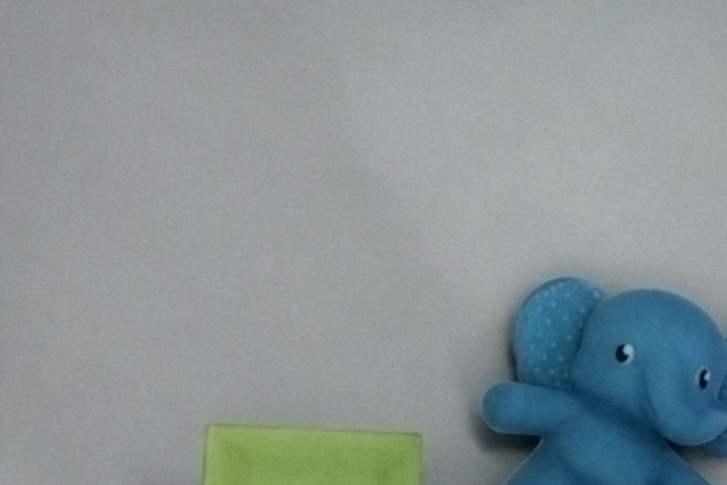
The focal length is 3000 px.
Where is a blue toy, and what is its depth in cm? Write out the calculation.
Position in the image: (637, 397)
Opposite edges: (489, 386), (710, 484)
Span in pixels = sqrt((710 - 489)^2 + (484 - 386)^2) = 242 px
Real span ≈ 6.6 cm
Depth = focal length * real span / span in pixels = 3000 * 6.6 / 242 = 81.8 cm
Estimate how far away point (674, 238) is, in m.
0.87
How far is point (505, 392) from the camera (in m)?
0.82
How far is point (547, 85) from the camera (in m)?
0.88
